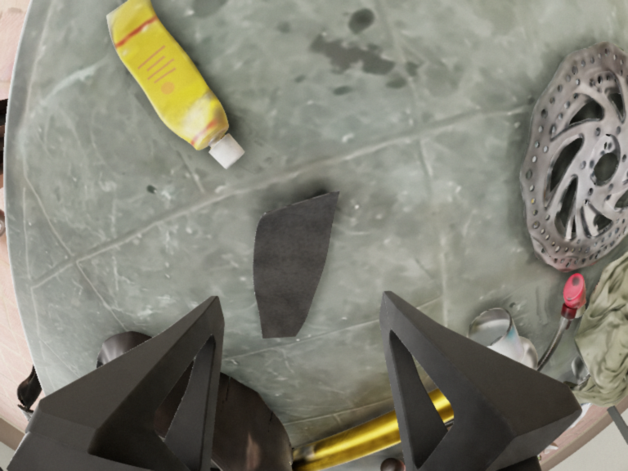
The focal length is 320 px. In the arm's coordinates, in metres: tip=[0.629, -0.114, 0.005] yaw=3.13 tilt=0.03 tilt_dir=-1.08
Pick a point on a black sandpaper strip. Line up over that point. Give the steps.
Black sandpaper strip: pixel (279, 235)
Spot straight below the gripper: (301, 233)
Gap right in the picture ~ -0.011 m
Gap up in the picture ~ -0.001 m
Picture right, in the arm's axes = (cos(yaw), sin(yaw)) = (cos(3.13), sin(3.13)) = (-1.000, 0.012)
Picture up, in the arm's axes = (-sin(yaw), cos(yaw)) = (-0.012, -1.000)
Move = gap right * picture right + gap up * picture up = -0.011 * (-1.000, 0.012) + (-0.001) * (-0.012, -1.000) = (0.011, 0.001) m
New position = tip + move = (0.629, -0.114) + (0.011, 0.001) = (0.640, -0.113) m
Distance to move = sqrt(0.011**2 + 0.001**2) = 0.011 m
Already lined up (within 0.02 m)? 0.011 < 0.02, so yes
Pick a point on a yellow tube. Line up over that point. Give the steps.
Yellow tube: pixel (145, 52)
Spot straight below the gripper: (301, 233)
Gap right in the picture ~ -0.067 m
Gap up in the picture ~ 0.099 m
Picture right, in the arm's axes = (cos(yaw), sin(yaw)) = (cos(3.13), sin(3.13)) = (-1.000, 0.012)
Picture up, in the arm's axes = (-sin(yaw), cos(yaw)) = (-0.012, -1.000)
Move = gap right * picture right + gap up * picture up = -0.067 * (-1.000, 0.012) + 0.099 * (-0.012, -1.000) = (0.066, -0.100) m
New position = tip + move = (0.629, -0.114) + (0.066, -0.100) = (0.695, -0.214) m
Distance to move = sqrt(0.066**2 + (-0.100)**2) = 0.120 m
Already lined up (within 0.02 m)? 0.120 >= 0.02, so no
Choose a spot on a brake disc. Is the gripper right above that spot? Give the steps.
Brake disc: pixel (621, 236)
Spot straight below the gripper: (301, 233)
Gap right in the picture ~ 0.263 m
Gap up in the picture ~ -0.008 m
Picture right, in the arm's axes = (cos(yaw), sin(yaw)) = (cos(3.13), sin(3.13)) = (-1.000, 0.012)
Picture up, in the arm's axes = (-sin(yaw), cos(yaw)) = (-0.012, -1.000)
Move = gap right * picture right + gap up * picture up = 0.263 * (-1.000, 0.012) + (-0.008) * (-0.012, -1.000) = (-0.263, 0.011) m
New position = tip + move = (0.629, -0.114) + (-0.263, 0.011) = (0.366, -0.103) m
Distance to move = sqrt((-0.263)**2 + 0.011**2) = 0.263 m
Lined up (within 0.02 m)? 0.263 >= 0.02, so no
